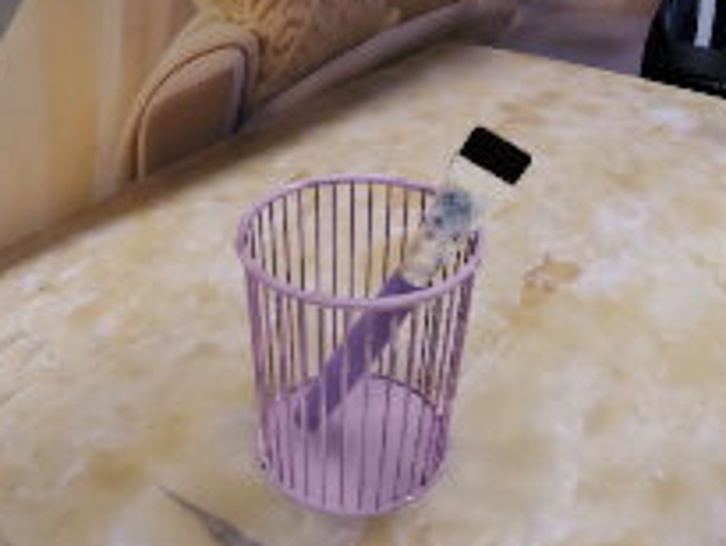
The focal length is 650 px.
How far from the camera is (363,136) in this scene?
0.522 metres

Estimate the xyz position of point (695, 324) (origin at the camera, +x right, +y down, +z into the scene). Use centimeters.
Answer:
(18.0, 3.1, 32.3)

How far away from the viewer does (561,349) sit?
12.17 inches

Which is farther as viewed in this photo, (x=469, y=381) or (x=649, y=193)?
(x=649, y=193)

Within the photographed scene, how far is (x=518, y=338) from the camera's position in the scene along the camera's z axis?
1.036ft

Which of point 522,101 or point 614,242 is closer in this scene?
point 614,242

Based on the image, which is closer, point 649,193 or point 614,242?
point 614,242

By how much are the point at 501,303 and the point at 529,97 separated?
34.3 cm

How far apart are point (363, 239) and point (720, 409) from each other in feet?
0.730

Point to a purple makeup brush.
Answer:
(486,182)

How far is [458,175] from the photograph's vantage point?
192 millimetres

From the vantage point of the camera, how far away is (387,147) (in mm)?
504

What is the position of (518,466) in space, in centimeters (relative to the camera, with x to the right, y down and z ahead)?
(6.3, 7.8, 25.0)

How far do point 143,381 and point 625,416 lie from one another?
21.6 cm

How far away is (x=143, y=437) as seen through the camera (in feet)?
0.838

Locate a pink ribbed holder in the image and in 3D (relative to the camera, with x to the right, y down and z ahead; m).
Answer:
(409, 444), at (0.019, 0.069, 0.256)

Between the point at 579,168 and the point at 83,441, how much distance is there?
392 mm

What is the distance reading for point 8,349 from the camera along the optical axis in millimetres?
293

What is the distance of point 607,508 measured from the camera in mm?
231
